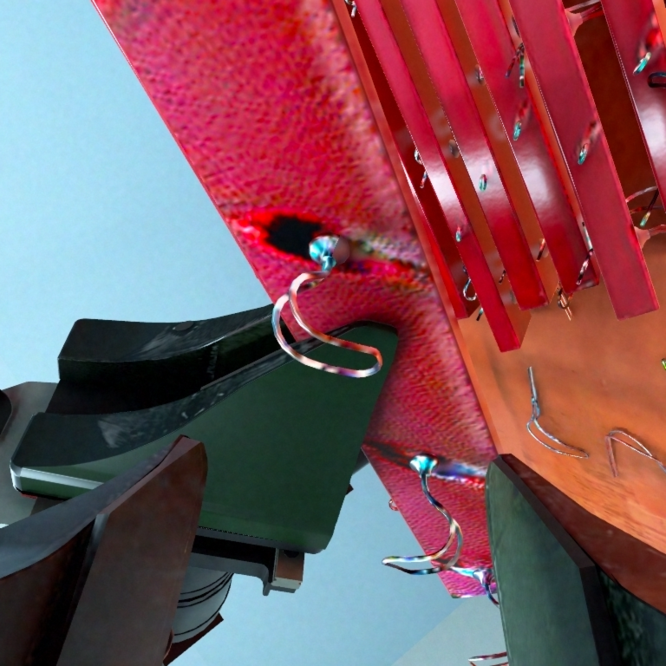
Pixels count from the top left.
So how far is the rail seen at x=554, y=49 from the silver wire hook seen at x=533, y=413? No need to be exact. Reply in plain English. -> approx 27 cm
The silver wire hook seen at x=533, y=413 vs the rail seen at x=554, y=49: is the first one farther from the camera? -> Yes.
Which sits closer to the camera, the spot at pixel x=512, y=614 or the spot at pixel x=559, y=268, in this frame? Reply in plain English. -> The spot at pixel x=512, y=614 is in front.
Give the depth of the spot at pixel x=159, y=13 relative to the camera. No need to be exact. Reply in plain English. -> It's about 12 cm away.
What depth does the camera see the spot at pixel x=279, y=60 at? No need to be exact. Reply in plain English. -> Maybe 13 cm.
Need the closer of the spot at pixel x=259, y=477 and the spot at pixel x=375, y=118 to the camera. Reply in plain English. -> The closer one is the spot at pixel x=375, y=118.
